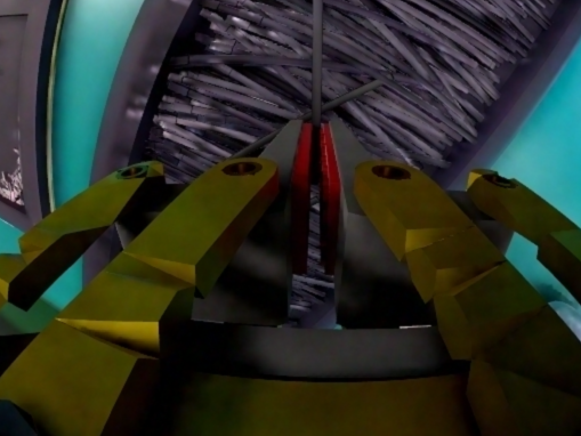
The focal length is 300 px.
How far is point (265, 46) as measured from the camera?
0.345 feet

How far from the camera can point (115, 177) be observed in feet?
0.141

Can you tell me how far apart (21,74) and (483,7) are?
236 mm

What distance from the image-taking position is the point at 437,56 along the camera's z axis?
0.102 m

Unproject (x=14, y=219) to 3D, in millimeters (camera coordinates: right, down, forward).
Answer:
(-213, -1, 157)

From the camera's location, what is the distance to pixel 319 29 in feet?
0.271

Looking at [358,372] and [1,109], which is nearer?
[358,372]

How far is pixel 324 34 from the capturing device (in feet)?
0.336

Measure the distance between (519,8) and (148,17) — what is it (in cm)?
16.1

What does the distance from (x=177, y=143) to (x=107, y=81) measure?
55 millimetres

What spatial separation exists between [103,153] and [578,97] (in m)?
0.256

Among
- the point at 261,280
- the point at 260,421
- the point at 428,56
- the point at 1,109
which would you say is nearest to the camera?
the point at 260,421

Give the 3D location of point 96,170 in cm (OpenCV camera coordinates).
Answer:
(-9.9, -2.5, 12.8)

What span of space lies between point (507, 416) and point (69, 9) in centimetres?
20.2

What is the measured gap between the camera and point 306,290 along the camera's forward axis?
172 mm

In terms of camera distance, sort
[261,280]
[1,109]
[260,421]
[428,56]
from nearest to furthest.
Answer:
1. [260,421]
2. [261,280]
3. [428,56]
4. [1,109]

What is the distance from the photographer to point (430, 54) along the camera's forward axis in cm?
10.2

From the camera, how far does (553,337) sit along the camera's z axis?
14 mm

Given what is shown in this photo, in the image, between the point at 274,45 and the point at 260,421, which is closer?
the point at 260,421

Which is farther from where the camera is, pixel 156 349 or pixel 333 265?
pixel 333 265

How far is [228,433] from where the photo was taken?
0.050 feet

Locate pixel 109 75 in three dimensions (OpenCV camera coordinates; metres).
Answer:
(-0.093, -0.073, 0.120)

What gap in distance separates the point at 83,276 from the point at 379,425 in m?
0.216
